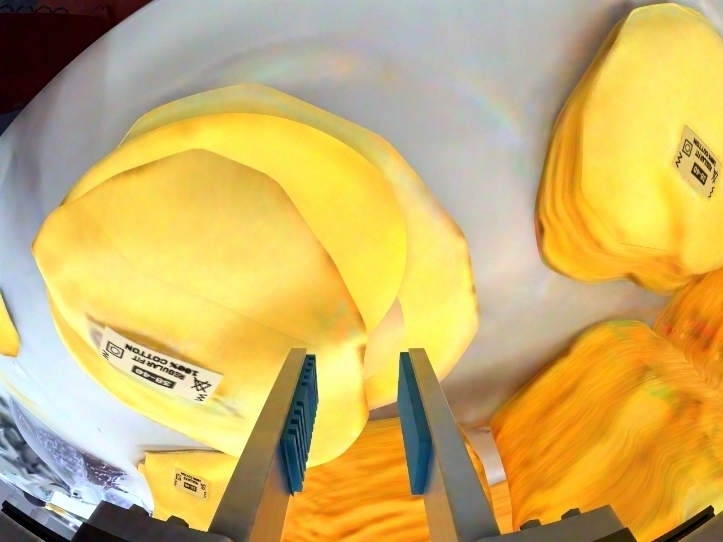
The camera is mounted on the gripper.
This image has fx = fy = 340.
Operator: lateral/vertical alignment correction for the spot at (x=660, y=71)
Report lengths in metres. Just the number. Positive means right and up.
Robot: (0.163, 0.143)
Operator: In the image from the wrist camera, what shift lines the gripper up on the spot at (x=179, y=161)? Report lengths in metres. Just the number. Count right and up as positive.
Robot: (-0.065, 0.078)
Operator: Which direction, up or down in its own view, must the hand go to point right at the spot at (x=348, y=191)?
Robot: up
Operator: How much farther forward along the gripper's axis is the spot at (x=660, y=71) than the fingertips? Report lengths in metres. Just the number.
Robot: 0.028
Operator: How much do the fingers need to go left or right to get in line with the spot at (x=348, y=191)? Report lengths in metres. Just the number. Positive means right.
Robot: -0.003
